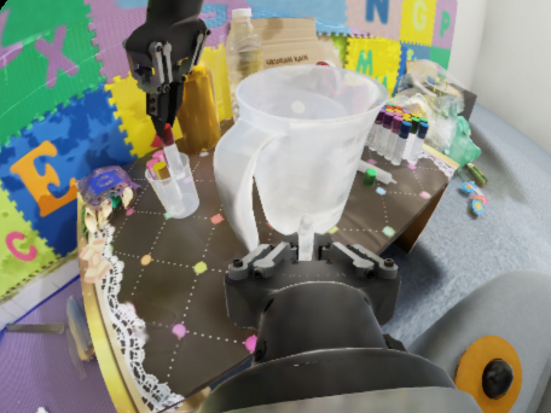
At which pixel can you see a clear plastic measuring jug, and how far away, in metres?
(302, 143), 0.166 metres

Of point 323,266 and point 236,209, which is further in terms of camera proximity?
point 236,209

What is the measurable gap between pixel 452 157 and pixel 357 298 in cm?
86.7

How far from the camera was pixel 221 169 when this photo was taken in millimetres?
166

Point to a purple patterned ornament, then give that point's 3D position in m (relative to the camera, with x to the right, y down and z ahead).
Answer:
(114, 179), at (-0.267, -0.046, 0.338)

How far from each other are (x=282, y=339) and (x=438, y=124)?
0.70m

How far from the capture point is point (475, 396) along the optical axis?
0.369 ft

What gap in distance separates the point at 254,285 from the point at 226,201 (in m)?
0.09

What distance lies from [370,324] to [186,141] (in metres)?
0.41

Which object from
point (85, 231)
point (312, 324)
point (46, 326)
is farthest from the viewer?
point (46, 326)

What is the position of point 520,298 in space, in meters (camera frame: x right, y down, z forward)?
(0.299, 0.113, 0.171)

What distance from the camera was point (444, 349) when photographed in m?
0.18

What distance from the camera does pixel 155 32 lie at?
0.14 meters

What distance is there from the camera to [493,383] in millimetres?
108

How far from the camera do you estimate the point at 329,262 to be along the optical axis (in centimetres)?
13.5

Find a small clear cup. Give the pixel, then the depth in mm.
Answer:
[183, 197], 279 mm

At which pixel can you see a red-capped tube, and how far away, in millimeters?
(173, 150), 264 millimeters

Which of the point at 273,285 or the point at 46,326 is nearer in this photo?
the point at 273,285

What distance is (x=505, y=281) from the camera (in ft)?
0.67

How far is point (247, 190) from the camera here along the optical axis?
0.17 metres

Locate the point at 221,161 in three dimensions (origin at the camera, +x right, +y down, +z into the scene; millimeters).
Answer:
(-37, -31, 163)
